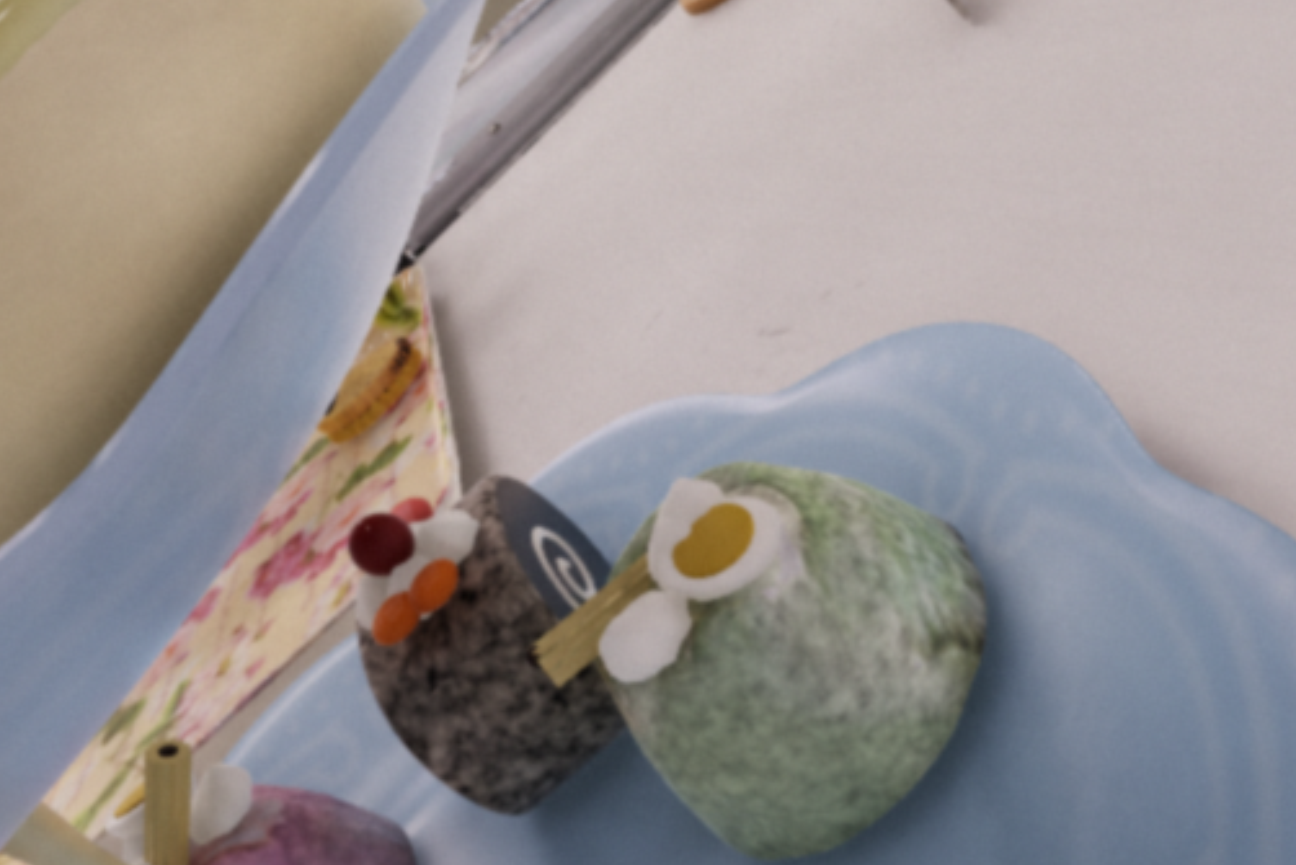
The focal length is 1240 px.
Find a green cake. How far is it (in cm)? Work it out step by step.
Location: (868, 631)
Edges: (648, 516), (931, 765)
Size in the image = √((931 - 648)² + (765 - 516)²) = 377 px
True size ≈ 4.9 cm
Depth = focal length · true size / size in the image = 1240 · 4.9 / 377 = 16.1 cm
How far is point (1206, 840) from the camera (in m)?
0.121
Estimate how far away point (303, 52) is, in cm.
8.0
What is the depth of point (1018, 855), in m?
0.145
